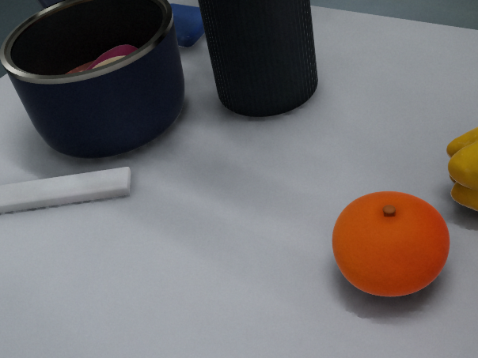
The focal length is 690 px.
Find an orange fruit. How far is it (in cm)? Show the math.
Location: (364, 249)
Edge pixels: (332, 243), (450, 243)
Size in the image = 450 − 332 = 118 px
True size ≈ 7.3 cm
Distance from the camera = focal length × true size / size in the image = 690 × 7.3 / 118 = 42.7 cm
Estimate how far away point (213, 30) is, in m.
0.594
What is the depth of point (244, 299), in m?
0.474
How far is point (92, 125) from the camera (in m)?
0.595
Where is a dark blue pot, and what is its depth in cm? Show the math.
Location: (118, 97)
Edge pixels: (0, 47), (184, 91)
Size in the image = √((184 − 0)² + (91 − 47)²) = 189 px
True size ≈ 17.2 cm
Distance from the camera = focal length × true size / size in the image = 690 × 17.2 / 189 = 62.8 cm
